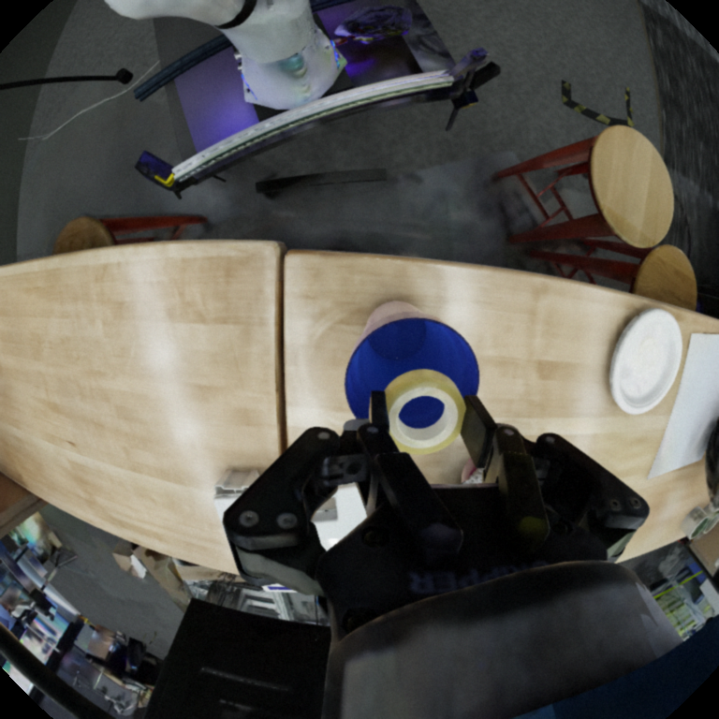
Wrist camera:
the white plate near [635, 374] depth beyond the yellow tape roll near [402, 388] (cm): 18
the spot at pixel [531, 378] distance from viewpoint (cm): 36
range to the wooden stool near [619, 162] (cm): 51
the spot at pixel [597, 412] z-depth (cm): 37
